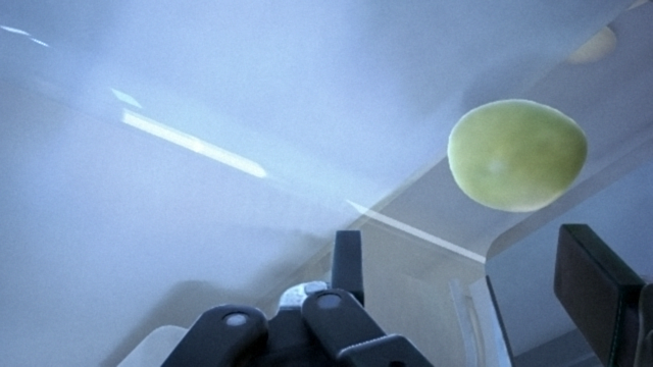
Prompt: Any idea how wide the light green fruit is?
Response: roughly 0.04 meters

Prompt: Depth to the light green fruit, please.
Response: roughly 0.18 meters

